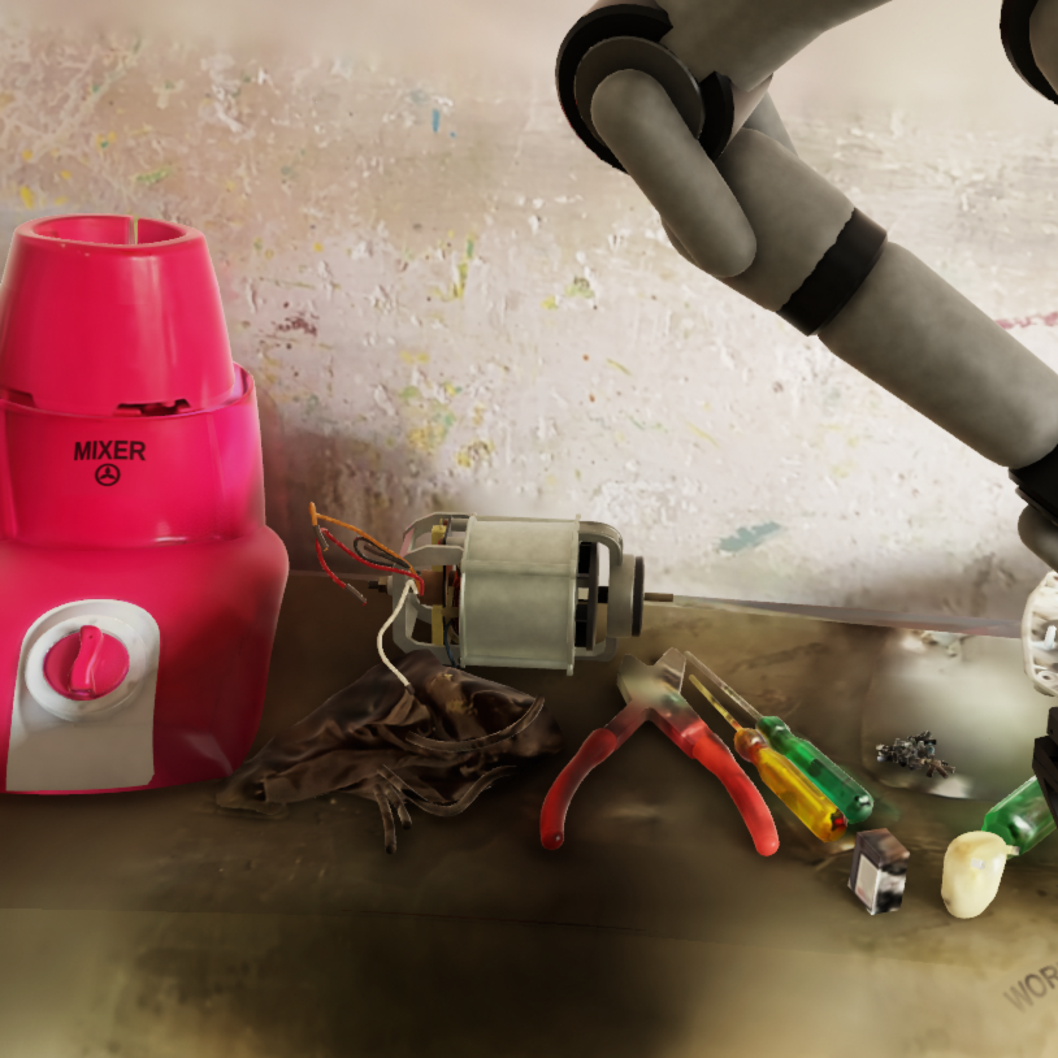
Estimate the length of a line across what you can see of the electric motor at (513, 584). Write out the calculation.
True span ≈ 10.1 cm
Endpoints: (512, 666), (514, 517)
Apparent span = √((514 − 512)² + (666 − 517)²) = 149 px
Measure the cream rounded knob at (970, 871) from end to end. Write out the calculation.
True span ≈ 5.0 cm
Endpoints: (949, 912), (992, 833)
Apparent span = √((992 − 949)² + (912 − 833)²) = 90 px
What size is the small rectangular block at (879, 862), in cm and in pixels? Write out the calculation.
True span ≈ 4.8 cm
Endpoints: (871, 915), (885, 828)
Apparent span = √((885 − 871)² + (915 − 828)²) = 88 px
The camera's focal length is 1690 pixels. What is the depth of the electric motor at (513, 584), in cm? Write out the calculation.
Depth = focal length × true span ÷ apparent span = 1690 × 10.1 ÷ 149 = 114.6 cm
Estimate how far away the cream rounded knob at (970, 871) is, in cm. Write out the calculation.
Depth = focal length × true span ÷ apparent span = 1690 × 5.0 ÷ 90 = 93.9 cm
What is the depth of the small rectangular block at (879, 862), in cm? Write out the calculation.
Depth = focal length × true span ÷ apparent span = 1690 × 4.8 ÷ 88 = 92.2 cm
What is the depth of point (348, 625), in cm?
118.4
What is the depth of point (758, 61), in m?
0.74
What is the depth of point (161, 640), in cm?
102.4
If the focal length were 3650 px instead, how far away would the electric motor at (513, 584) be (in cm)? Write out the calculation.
Depth = focal length × true span ÷ apparent span = 3650 × 10.1 ÷ 149 = 247.4 cm
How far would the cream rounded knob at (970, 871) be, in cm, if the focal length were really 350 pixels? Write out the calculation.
Depth = focal length × true span ÷ apparent span = 350 × 5.0 ÷ 90 = 19.4 cm
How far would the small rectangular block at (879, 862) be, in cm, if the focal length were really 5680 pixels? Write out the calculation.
Depth = focal length × true span ÷ apparent span = 5680 × 4.8 ÷ 88 = 309.8 cm
